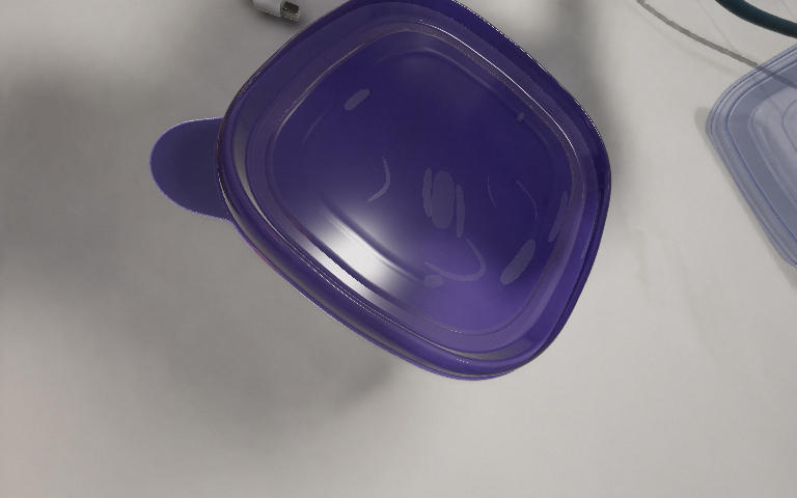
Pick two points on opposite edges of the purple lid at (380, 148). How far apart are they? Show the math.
Actual size: about 16.4 cm
Edges: (263, 63), (580, 293)
Size in the image = sqrt((580 - 263)^2 + (293 - 63)^2) = 392 px
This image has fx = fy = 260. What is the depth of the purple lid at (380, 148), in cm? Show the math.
Distance from the camera = focal length * actual size / size in the image = 260 * 16.4 / 392 = 10.9 cm
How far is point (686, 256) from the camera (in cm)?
15.9
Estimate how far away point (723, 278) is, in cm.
16.4
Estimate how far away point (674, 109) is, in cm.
19.4
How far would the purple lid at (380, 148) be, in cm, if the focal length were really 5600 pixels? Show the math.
Distance from the camera = focal length * actual size / size in the image = 5600 * 16.4 / 392 = 234.3 cm
